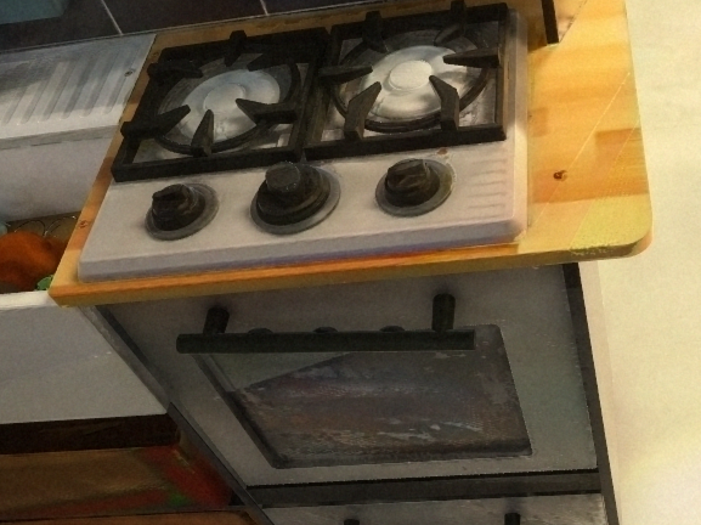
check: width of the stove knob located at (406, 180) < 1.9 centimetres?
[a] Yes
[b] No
b
